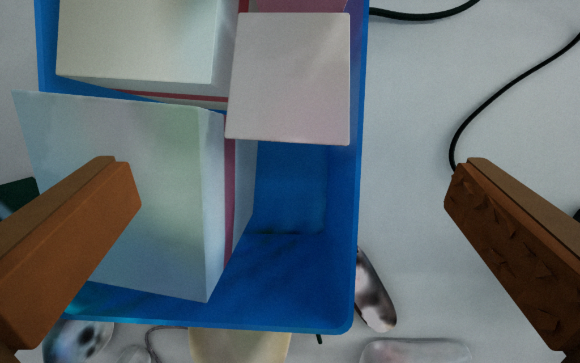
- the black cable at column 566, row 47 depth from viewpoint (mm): 278
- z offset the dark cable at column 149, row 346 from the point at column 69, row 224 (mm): 289
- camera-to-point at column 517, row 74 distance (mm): 287
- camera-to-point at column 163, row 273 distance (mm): 140
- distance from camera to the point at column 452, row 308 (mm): 328
